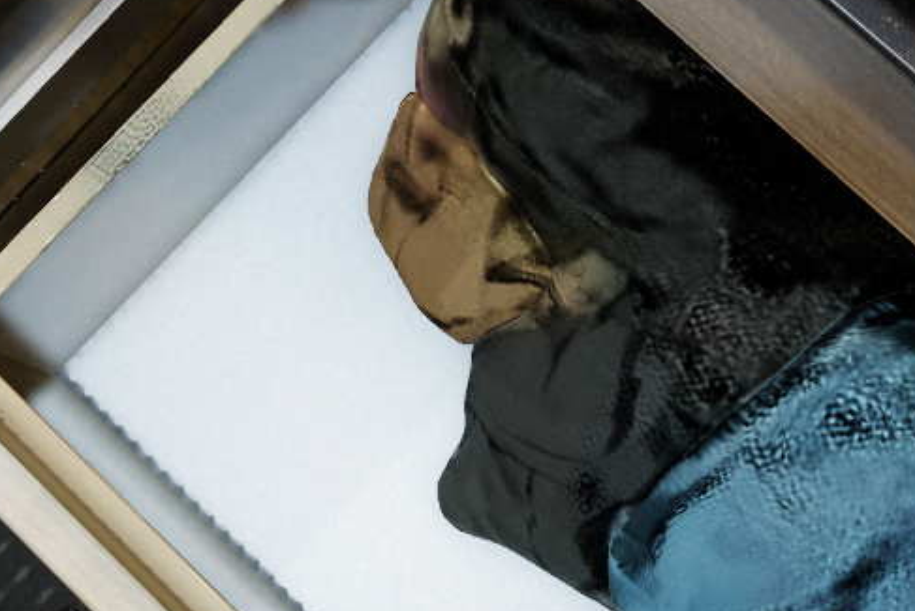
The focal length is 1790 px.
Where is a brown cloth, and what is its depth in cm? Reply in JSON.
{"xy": [487, 235], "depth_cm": 78.7}
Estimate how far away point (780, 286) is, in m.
0.73
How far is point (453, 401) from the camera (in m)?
0.81
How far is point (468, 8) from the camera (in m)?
0.79
